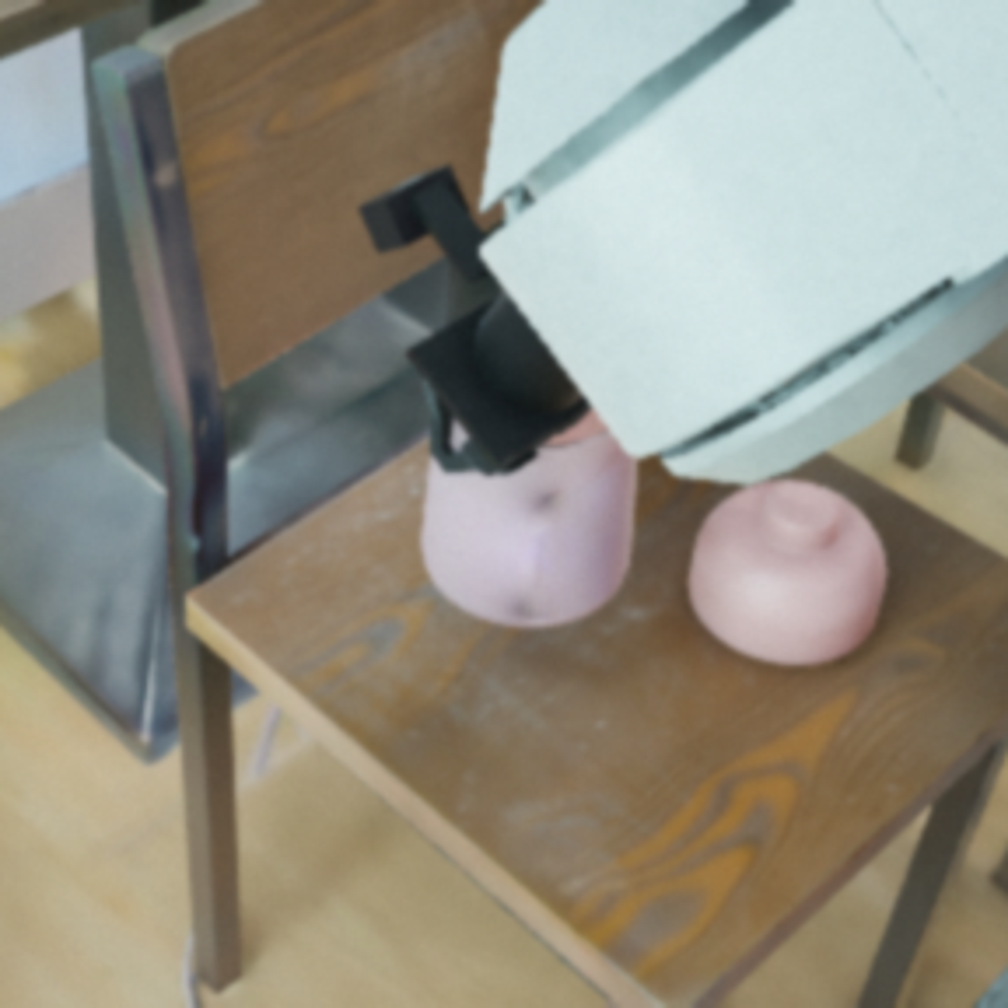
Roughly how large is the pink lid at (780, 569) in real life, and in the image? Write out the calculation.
Real size: about 10.4 cm
Edges: (697, 549), (881, 595)
Size in pixels = sqrt((881 - 697)^2 + (595 - 549)^2) = 190 px
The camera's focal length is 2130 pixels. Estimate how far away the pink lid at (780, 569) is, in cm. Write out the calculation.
Depth = focal length * real size / size in pixels = 2130 * 10.4 / 190 = 116.6 cm
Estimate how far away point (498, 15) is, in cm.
118.4
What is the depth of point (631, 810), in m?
1.111
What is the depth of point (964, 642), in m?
1.204
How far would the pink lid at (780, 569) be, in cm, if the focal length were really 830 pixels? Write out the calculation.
Depth = focal length * real size / size in pixels = 830 * 10.4 / 190 = 45.4 cm
